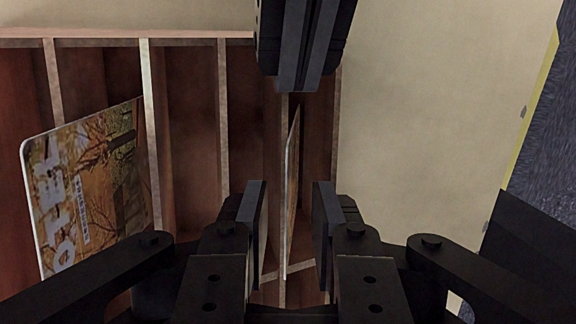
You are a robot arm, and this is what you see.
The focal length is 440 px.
Question: the point at (27,282) further from lens than the point at (447,224)
A) Yes B) No
Answer: B

Question: Depth to the card at (289,203), please.
A) 0.240 meters B) 0.170 meters C) 0.337 meters
Answer: B

Question: quick q: the point at (409,261) under 0.2 meters from the cam?
A) Yes B) No
Answer: A

Question: Estimate the distance between the camera and the point at (221,226).
A) 0.114 meters B) 0.056 meters
Answer: A

Question: Depth of the point at (161,71) from the viewer?
A) 0.267 meters B) 0.175 meters
Answer: B

Question: Less than 0.36 meters from the camera: is that where the point at (107,242) is?
A) Yes B) No
Answer: A

Question: Report the depth value at the point at (85,22).
A) 0.437 meters B) 1.599 meters C) 0.836 meters D) 0.228 meters
Answer: D

